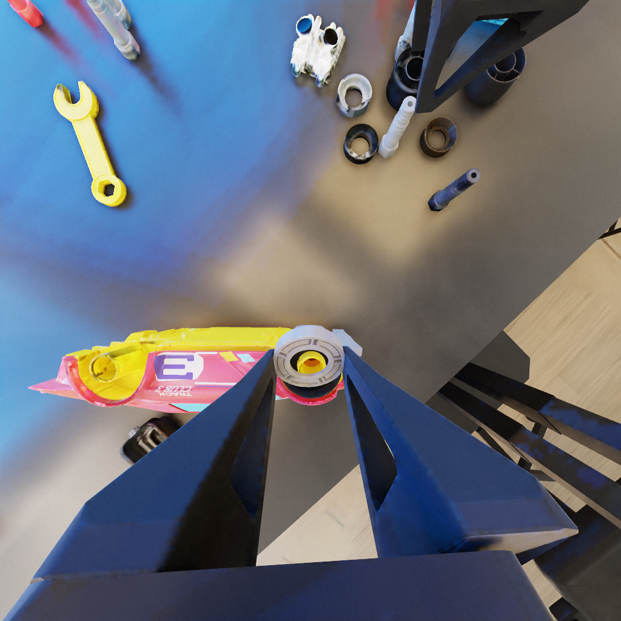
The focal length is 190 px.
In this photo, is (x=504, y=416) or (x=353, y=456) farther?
(x=504, y=416)

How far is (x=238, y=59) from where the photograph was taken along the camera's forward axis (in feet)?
0.71

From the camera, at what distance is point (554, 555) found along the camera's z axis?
621 millimetres

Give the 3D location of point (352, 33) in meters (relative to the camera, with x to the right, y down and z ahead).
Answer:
(0.048, -0.315, 0.216)

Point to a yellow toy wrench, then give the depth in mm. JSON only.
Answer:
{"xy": [104, 167], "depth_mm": 219}

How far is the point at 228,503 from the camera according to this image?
0.153ft

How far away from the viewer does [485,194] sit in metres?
0.23

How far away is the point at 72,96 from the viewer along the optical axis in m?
0.22

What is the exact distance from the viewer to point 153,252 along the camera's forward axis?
0.756ft

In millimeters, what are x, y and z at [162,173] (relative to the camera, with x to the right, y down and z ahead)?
(-174, -162, 224)

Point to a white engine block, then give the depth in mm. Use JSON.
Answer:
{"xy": [325, 43], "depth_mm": 198}

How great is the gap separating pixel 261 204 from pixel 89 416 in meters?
0.34

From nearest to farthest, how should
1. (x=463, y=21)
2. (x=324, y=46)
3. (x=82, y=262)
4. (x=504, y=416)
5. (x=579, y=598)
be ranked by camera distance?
1. (x=463, y=21)
2. (x=324, y=46)
3. (x=82, y=262)
4. (x=504, y=416)
5. (x=579, y=598)

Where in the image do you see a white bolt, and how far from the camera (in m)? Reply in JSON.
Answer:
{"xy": [408, 107], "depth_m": 0.172}

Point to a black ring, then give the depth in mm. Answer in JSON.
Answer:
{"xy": [352, 134], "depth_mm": 220}

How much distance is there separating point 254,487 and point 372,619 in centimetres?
6.3

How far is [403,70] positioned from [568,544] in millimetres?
1325

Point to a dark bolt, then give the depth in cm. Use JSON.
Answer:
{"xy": [442, 202], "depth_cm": 21.3}

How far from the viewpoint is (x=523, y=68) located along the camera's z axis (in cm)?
19.8

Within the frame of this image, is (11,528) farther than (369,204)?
Yes

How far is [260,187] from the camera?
226 mm

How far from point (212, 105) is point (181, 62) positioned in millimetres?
57
